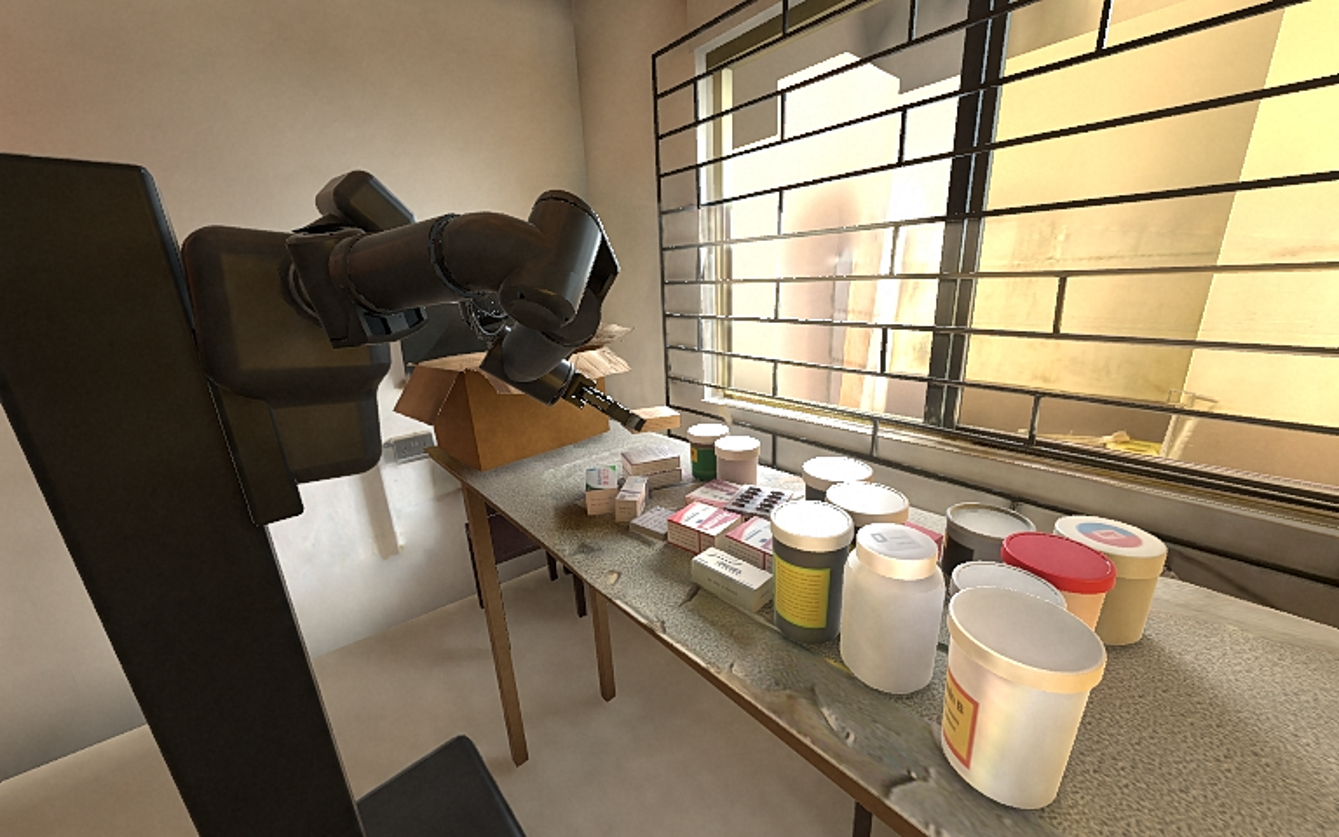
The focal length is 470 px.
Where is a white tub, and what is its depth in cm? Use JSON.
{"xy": [1024, 726], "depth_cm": 31.8}
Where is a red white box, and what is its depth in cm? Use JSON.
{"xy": [705, 525], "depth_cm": 67.4}
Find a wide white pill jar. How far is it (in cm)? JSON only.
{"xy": [890, 574], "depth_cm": 41.1}
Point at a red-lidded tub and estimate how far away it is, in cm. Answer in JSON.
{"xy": [1066, 567], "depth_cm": 43.7}
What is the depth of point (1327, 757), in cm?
36.7
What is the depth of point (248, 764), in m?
0.732
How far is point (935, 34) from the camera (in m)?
1.087
